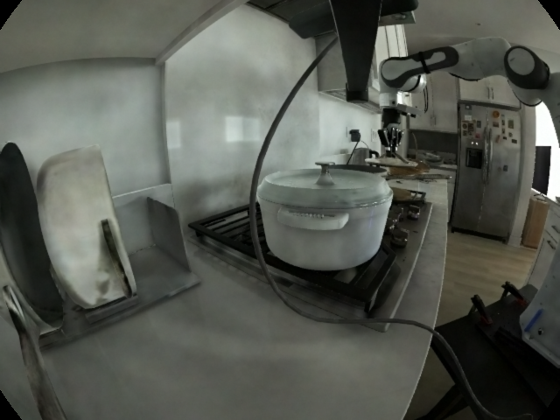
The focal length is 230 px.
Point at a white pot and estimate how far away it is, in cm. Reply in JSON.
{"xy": [326, 236], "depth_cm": 30.9}
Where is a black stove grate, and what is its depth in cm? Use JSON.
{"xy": [353, 292], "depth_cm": 28.9}
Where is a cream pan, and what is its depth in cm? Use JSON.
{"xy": [62, 213], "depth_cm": 18.3}
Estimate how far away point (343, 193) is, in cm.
29.4
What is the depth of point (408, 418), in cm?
65.4
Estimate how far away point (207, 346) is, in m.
0.25
